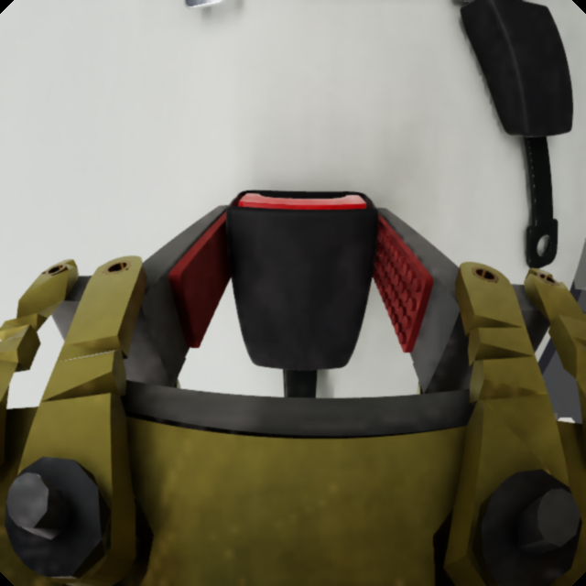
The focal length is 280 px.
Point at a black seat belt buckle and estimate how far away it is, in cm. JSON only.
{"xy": [281, 312], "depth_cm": 9.8}
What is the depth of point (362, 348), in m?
0.165
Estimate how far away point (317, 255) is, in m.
0.086
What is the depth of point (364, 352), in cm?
16.7
